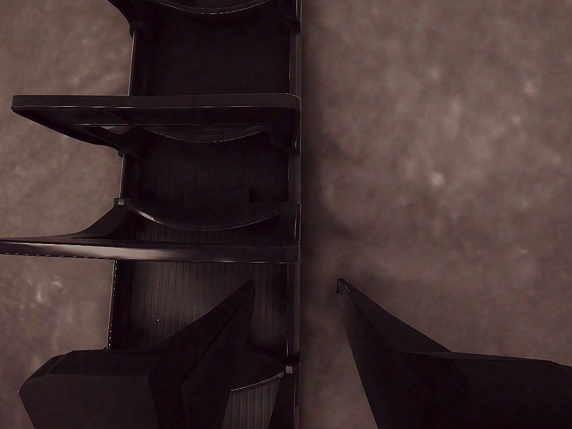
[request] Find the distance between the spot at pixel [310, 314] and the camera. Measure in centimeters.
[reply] 14.0cm
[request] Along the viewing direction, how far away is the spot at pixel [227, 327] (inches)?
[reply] 3.2in
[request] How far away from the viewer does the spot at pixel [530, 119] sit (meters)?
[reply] 0.149m
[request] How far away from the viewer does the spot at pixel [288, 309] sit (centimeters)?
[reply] 11.9cm
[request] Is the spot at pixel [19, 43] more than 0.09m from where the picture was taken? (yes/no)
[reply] Yes
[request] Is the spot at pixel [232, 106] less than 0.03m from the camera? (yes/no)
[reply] No
